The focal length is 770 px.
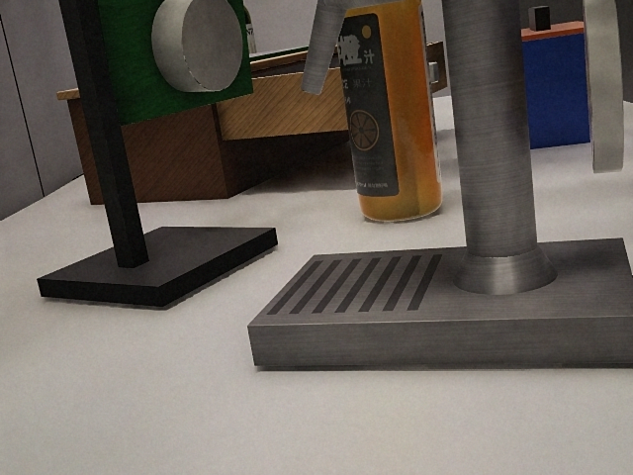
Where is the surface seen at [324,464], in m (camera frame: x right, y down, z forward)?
(0.002, 0.065, 0.220)

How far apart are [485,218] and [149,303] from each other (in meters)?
0.177

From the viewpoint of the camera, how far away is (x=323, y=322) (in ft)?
0.906

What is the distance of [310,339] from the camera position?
278 millimetres

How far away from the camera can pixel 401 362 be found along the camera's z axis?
0.271 metres

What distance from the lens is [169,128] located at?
0.618 m

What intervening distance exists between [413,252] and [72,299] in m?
0.185

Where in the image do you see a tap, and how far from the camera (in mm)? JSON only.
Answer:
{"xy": [353, 311], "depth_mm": 282}

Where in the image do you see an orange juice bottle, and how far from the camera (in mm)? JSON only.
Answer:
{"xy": [396, 163], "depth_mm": 454}

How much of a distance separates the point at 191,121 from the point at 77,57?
22.4cm

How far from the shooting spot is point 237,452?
23.4 cm

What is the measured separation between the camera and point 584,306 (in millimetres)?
255

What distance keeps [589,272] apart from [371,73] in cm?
20.3

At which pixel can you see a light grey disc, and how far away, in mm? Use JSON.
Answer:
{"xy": [184, 39], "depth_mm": 417}

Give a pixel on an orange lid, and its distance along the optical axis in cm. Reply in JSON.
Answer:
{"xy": [536, 31], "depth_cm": 64.4}

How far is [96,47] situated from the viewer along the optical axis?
0.384 metres

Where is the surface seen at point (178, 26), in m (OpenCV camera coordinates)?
(-0.074, -0.114, 0.416)

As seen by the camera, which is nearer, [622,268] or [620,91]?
[620,91]

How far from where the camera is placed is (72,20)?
1.240ft

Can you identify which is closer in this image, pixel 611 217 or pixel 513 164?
pixel 513 164

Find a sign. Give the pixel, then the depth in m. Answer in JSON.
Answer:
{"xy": [97, 52], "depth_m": 0.385}

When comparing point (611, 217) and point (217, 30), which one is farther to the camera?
point (217, 30)
